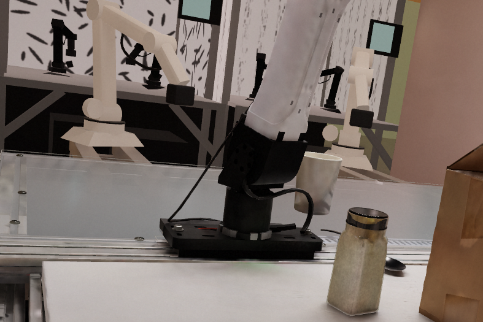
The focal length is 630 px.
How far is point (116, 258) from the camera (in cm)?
71.9
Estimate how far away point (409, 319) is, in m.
0.67
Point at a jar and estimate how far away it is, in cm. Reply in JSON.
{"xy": [363, 293], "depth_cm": 65.0}
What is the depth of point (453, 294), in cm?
64.5
